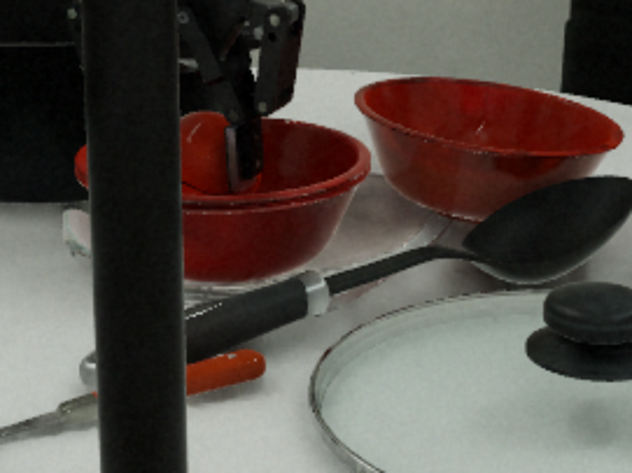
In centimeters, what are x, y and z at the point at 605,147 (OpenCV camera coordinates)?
(16.6, -5.1, 91.4)

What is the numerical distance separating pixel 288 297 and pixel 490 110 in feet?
1.026

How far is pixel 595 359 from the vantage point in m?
0.671

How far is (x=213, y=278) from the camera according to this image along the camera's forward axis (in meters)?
0.830

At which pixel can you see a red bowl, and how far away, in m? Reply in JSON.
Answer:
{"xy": [495, 159], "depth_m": 0.888}

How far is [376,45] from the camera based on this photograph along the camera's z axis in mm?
2161

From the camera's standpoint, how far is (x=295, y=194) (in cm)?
80.0

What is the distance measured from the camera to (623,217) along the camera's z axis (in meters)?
0.850

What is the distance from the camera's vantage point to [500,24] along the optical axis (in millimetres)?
2083

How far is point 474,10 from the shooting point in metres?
2.091

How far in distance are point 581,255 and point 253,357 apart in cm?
20.8

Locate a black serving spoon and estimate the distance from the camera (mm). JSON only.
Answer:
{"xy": [544, 248], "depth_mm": 884}

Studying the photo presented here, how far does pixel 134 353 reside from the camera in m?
0.470

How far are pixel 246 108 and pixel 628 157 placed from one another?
36.5 centimetres

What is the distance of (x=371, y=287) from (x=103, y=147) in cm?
40.8

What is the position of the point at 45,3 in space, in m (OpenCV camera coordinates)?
(-0.203, -0.175, 1.164)

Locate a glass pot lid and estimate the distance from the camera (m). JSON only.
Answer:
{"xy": [551, 415], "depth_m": 0.643}
